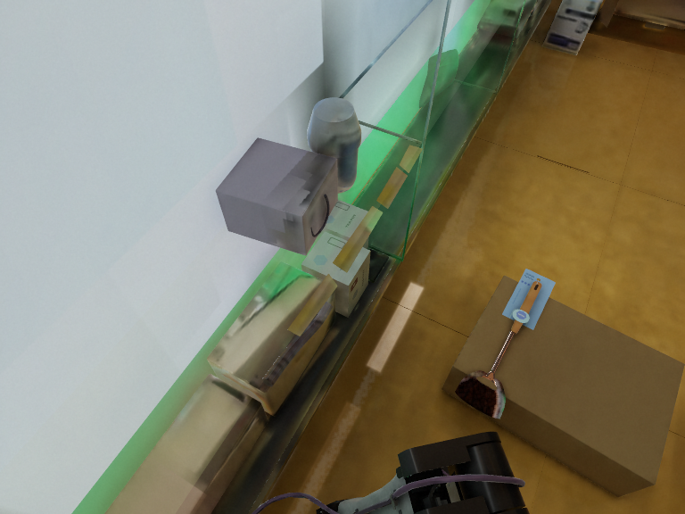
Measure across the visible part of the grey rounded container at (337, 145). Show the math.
Physical size ≈ 7.8 cm
Edges: (308, 145), (360, 145)
Size in pixels = 360 - 308 = 52 px
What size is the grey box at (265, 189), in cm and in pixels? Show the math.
Physical size ≈ 16.2 cm
Edges: (225, 176), (331, 210)
Size in pixels = √((331 - 225)² + (210 - 176)²) = 111 px
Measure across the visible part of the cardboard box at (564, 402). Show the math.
Physical size ≈ 32.7 cm
Edges: (541, 450), (604, 324)
Size in pixels = √((604 - 541)² + (450 - 324)²) = 141 px
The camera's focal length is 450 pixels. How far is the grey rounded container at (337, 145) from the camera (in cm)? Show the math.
Distance from the camera = focal length · physical size / size in pixels = 450 · 7.8 / 52 = 67.5 cm
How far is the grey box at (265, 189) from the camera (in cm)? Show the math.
Distance from the camera = focal length · physical size / size in pixels = 450 · 16.2 / 111 = 65.7 cm
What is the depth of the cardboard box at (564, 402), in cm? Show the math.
Distance from the camera = focal length · physical size / size in pixels = 450 · 32.7 / 141 = 104.4 cm
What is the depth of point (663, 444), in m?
0.902
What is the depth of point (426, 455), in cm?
50.2
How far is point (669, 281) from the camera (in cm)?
130.8
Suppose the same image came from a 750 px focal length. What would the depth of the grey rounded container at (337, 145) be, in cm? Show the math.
Distance from the camera = focal length · physical size / size in pixels = 750 · 7.8 / 52 = 112.5 cm
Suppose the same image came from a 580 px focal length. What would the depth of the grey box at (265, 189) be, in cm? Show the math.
Distance from the camera = focal length · physical size / size in pixels = 580 · 16.2 / 111 = 84.6 cm
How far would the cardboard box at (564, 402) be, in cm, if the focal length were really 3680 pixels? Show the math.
Distance from the camera = focal length · physical size / size in pixels = 3680 · 32.7 / 141 = 853.4 cm
